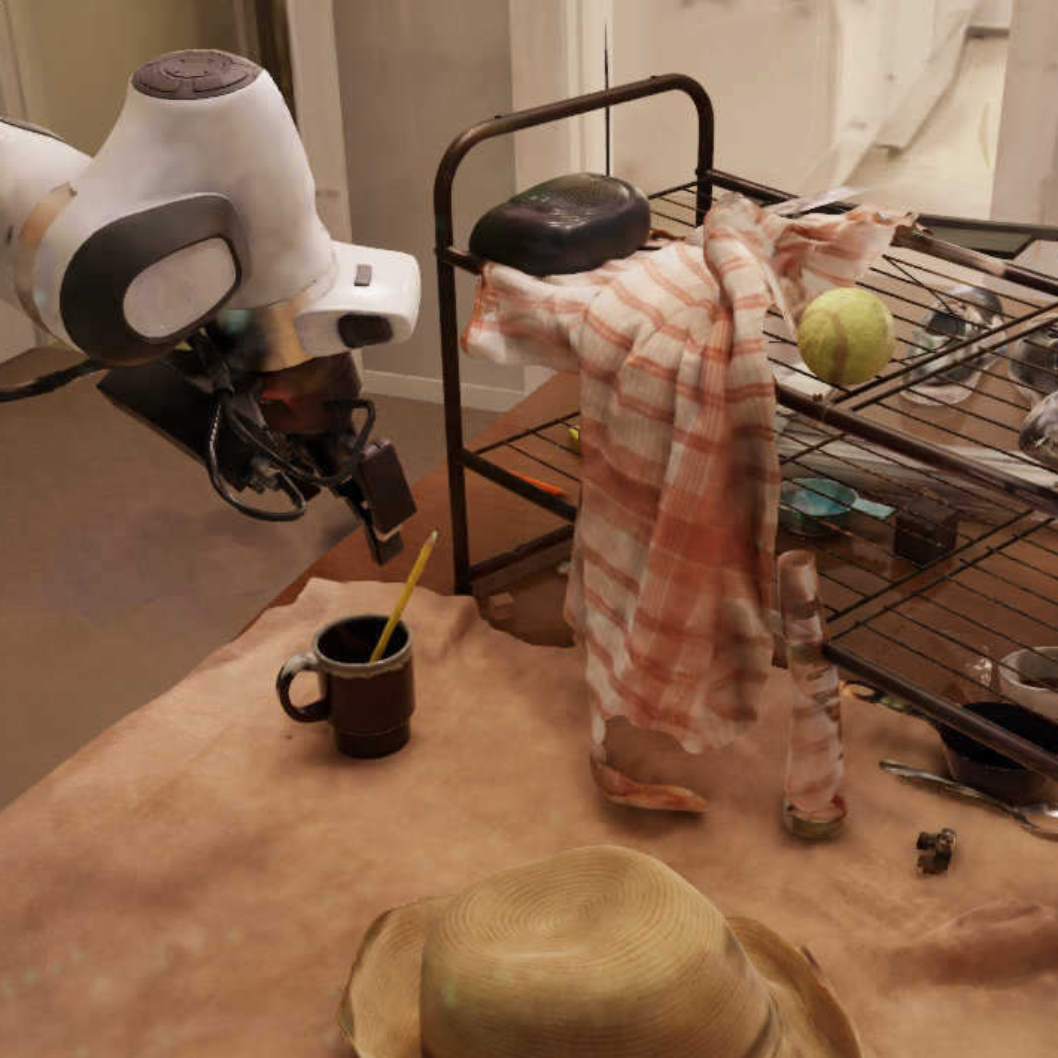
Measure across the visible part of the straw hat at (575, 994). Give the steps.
Actual size ≈ 29.0 cm
Endpoints: (344, 994), (832, 994)
Apparent size = 832 − 344 = 488 px
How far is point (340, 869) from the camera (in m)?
1.204
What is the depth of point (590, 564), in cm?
126.5
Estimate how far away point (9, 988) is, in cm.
110.4
